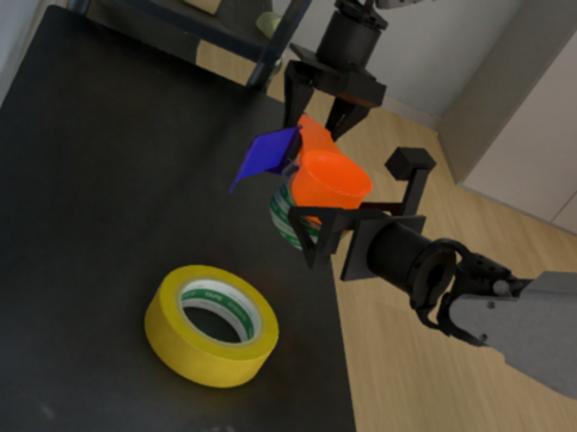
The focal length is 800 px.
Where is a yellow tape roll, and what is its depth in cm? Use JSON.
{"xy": [245, 314], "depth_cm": 76.9}
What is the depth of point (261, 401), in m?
0.727
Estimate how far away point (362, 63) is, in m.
0.877
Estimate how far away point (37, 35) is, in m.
1.006
